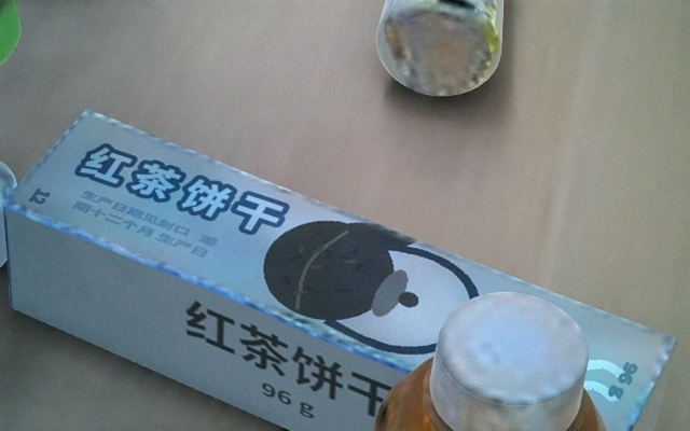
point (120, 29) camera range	32.2 inches
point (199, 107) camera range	31.0 inches
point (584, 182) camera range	30.2 inches
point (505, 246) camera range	29.1 inches
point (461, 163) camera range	30.4 inches
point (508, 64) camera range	32.0 inches
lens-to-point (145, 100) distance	31.0 inches
